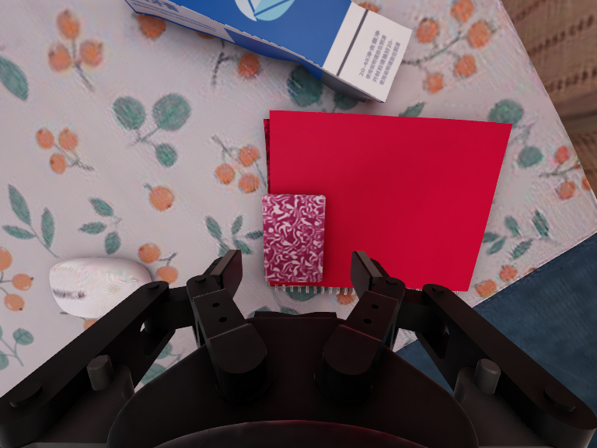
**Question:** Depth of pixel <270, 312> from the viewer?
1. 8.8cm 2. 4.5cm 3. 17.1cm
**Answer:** 1

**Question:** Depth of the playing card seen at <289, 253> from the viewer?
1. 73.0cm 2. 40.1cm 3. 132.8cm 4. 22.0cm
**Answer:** 4

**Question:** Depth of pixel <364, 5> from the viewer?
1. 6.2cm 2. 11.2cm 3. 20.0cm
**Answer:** 3

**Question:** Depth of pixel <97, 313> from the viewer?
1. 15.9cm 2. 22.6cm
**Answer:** 2

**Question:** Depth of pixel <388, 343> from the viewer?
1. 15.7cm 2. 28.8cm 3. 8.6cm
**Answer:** 3

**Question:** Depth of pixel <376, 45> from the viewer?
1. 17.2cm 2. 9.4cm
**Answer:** 1

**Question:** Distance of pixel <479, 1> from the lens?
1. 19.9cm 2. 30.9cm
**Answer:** 1

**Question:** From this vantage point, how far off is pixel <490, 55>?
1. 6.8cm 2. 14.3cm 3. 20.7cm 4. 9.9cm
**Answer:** 3

